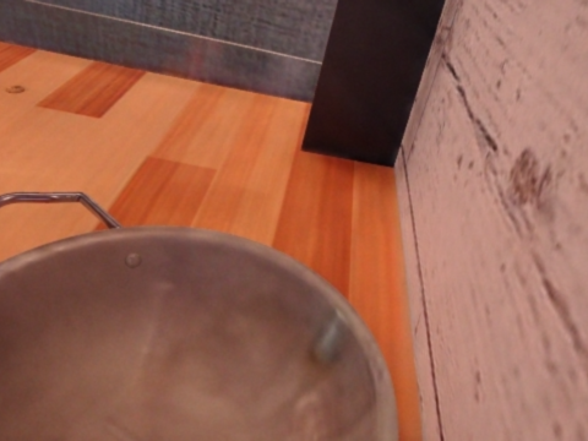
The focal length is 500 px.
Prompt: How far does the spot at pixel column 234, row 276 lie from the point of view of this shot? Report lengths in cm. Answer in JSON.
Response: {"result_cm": 14}

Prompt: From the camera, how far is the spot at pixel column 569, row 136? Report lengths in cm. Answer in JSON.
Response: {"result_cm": 8}

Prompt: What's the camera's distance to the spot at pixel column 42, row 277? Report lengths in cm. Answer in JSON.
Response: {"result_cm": 12}

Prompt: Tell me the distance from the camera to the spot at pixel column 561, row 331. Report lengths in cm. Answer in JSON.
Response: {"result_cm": 7}

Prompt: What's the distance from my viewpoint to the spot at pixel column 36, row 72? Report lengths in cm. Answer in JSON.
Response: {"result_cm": 26}

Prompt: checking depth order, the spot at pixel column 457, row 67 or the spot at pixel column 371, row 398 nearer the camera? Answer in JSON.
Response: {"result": "spot at pixel column 371, row 398"}

